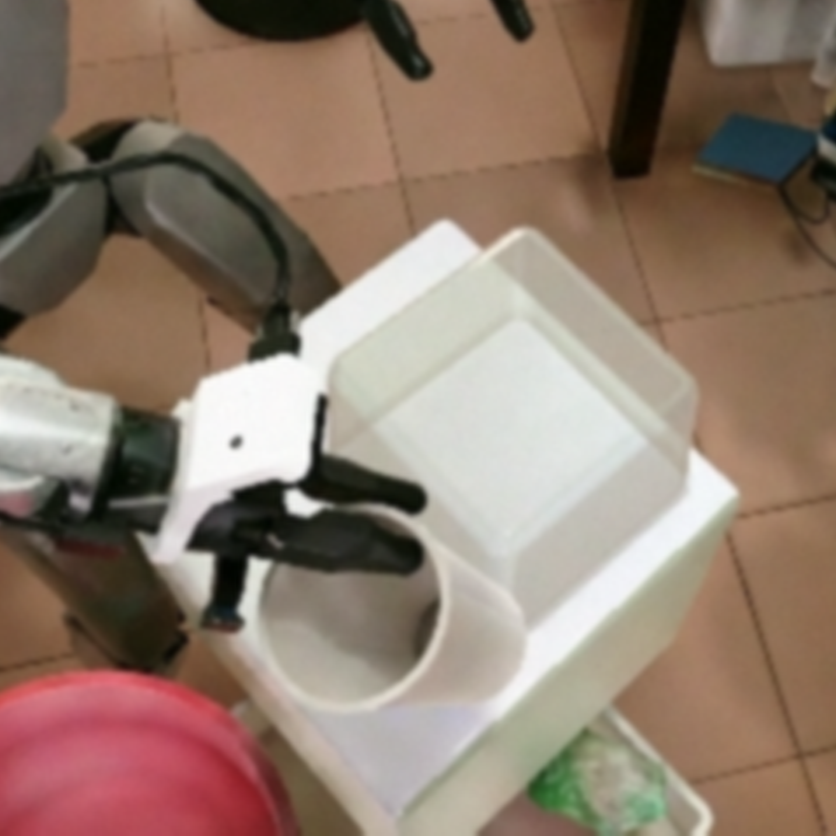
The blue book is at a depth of 1.95 meters.
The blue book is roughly 0.14 meters across.
